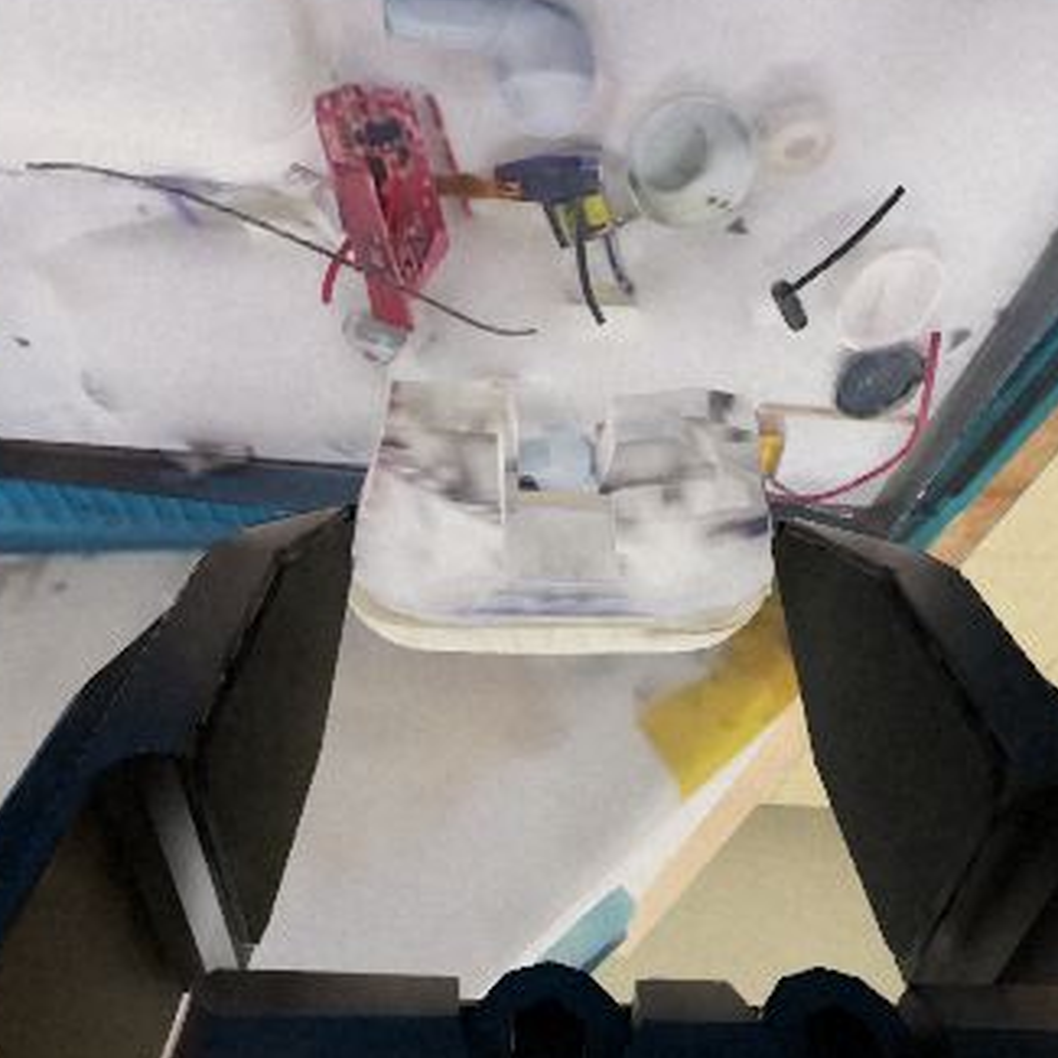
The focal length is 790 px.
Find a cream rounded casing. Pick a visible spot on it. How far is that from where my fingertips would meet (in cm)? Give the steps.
Where the fingertips would meet: at (566, 526), depth ≈ 10.7 cm
Cream rounded casing: at (444, 512), depth ≈ 9.3 cm
Ahead = object depth − fingertip depth = 9.3 − 10.7 = -1.4 cm
Right of the fingertips ≈ -1.5 cm
Down from the fingertips ≈ -0.2 cm
Distance = √(ahead² + right² + down²) = √((-1.4)² + (-1.5)² + (-0.2)²) = 2.1 cm
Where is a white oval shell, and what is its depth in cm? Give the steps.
Location: (883, 291)
Edges: (863, 350), (916, 244)
Span in pixels = √((916 − 863)² + (350 − 244)²) = 119 px
Real span ≈ 1.7 cm
Distance from the camera = focal length × real span / span in pixels = 790 × 1.7 / 119 = 11.3 cm
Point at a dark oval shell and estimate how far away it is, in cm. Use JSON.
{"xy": [883, 372], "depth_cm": 13.8}
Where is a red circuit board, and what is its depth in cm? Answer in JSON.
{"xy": [372, 122], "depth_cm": 10.3}
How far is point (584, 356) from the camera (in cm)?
13.8
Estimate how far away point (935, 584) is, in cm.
7.4
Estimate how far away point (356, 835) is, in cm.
13.7
